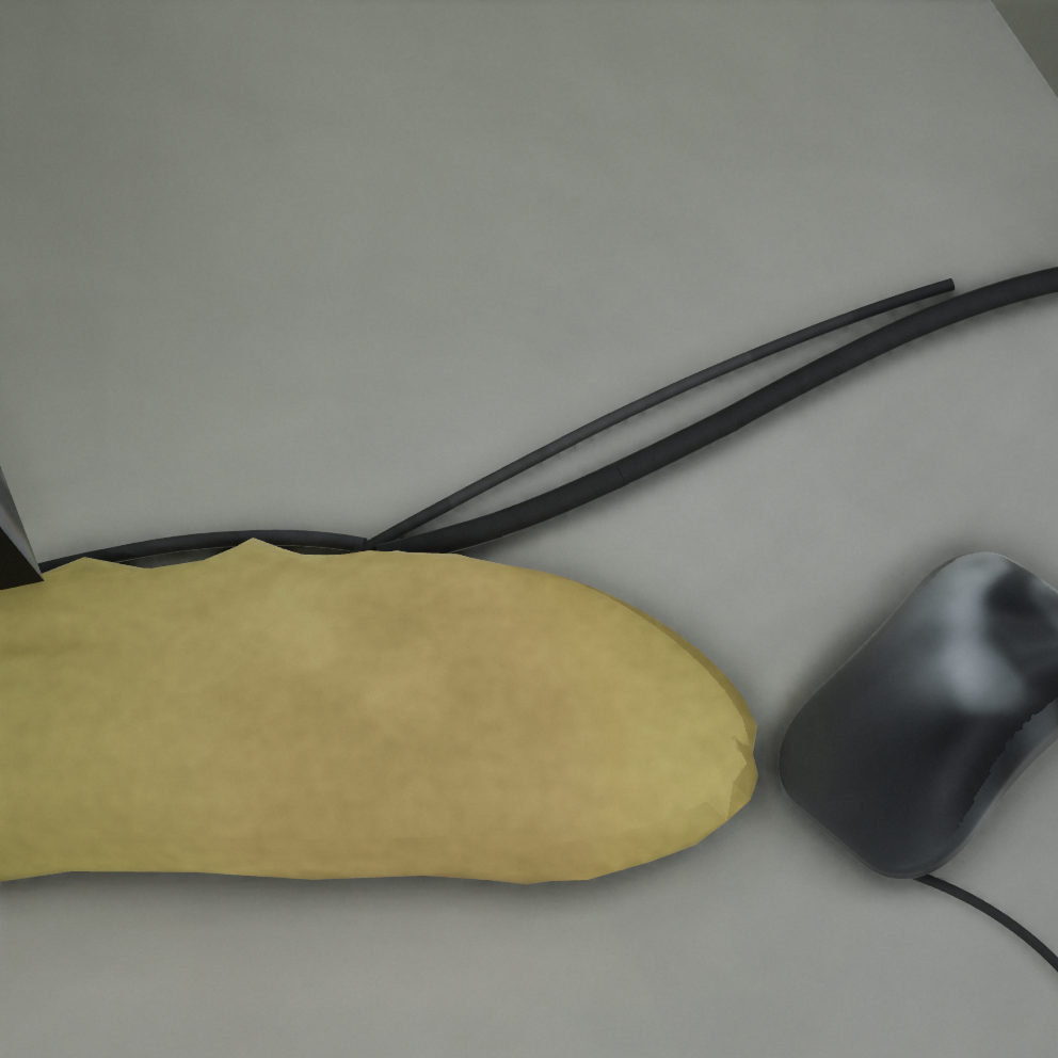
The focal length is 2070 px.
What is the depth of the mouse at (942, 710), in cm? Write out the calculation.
Actual span ≈ 9.4 cm
Endpoints: (829, 836), (1053, 588)
Span in the image = √((1053 - 829)² + (836 - 588)²) = 334 px
Depth = focal length · actual span / span in the image = 2070 · 9.4 / 334 = 58.3 cm
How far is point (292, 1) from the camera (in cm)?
73.7
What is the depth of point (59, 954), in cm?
58.8
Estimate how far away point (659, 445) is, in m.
0.635
